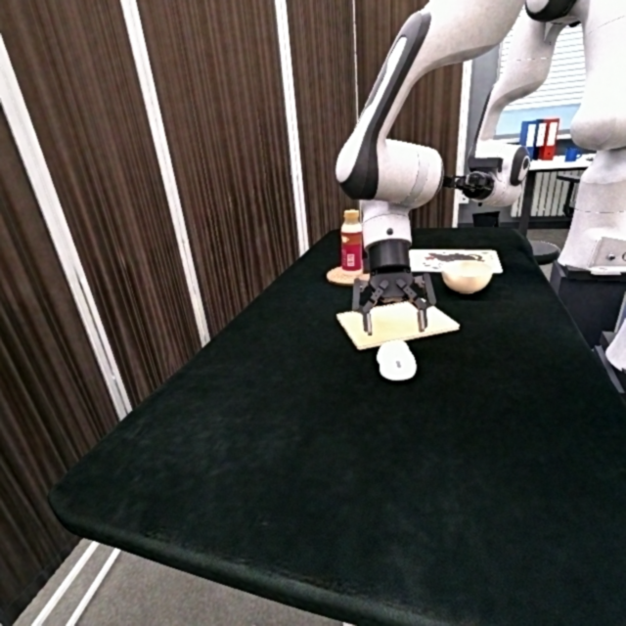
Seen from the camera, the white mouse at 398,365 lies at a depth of 64 centimetres.
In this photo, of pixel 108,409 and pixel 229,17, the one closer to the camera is pixel 108,409.
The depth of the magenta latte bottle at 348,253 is 106 centimetres.
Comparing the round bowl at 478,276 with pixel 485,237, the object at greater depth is pixel 485,237.
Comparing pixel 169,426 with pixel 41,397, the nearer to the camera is pixel 169,426.
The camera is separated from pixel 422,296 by 94 centimetres.
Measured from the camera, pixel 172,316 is 148 centimetres away.
